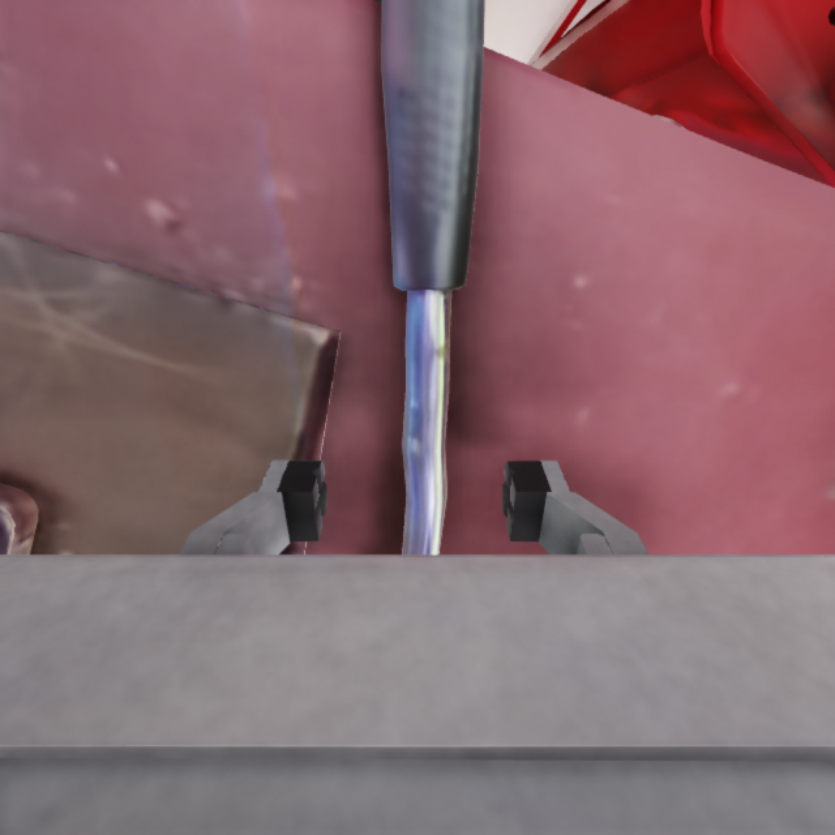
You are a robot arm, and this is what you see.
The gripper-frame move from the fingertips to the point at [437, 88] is 0.6 centimetres to the right, 10.0 centimetres up and 1.4 centimetres forward.
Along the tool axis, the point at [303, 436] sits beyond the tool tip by 1.4 centimetres.
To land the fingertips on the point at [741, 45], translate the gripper 20.6 centimetres to the right, 13.5 centimetres up and 27.2 centimetres forward.
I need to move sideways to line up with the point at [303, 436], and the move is 3.6 centimetres to the left.
